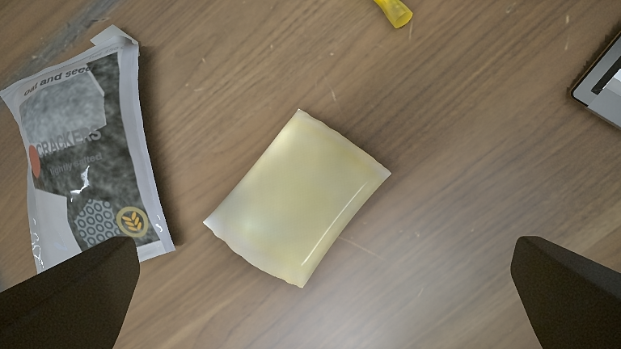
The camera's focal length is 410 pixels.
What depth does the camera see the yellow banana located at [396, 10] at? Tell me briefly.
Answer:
Roughly 26.6 centimeters from the viewpoint.
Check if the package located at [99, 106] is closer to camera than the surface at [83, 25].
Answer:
yes
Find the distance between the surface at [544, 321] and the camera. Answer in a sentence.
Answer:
The camera is 8.2 centimeters from the surface at [544, 321].
